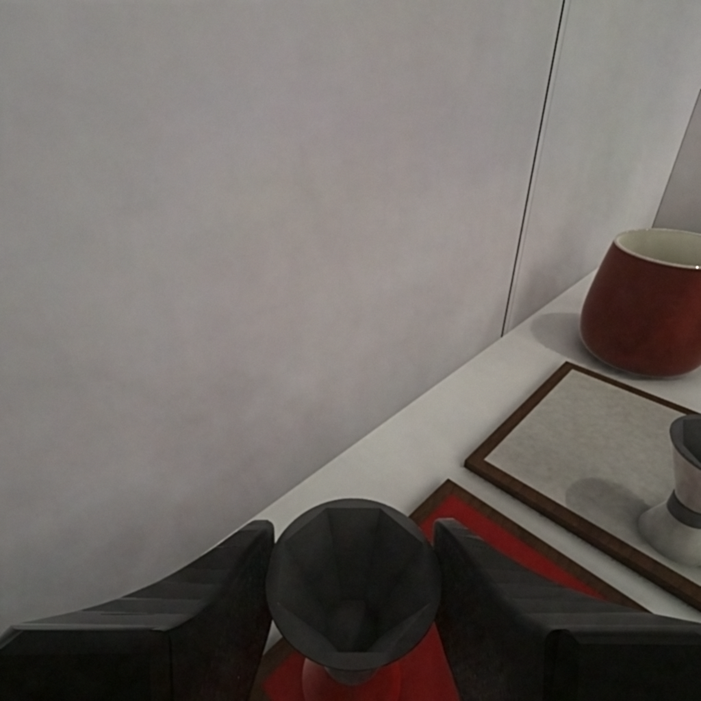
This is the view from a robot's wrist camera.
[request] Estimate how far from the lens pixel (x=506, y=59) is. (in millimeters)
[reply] 247 mm
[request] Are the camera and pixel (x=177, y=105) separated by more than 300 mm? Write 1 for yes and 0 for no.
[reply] 0
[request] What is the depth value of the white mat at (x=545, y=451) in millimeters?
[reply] 268 mm
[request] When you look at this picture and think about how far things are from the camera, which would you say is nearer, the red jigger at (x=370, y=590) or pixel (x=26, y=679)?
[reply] pixel (x=26, y=679)
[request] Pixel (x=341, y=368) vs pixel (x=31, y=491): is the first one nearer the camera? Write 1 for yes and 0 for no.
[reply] 0
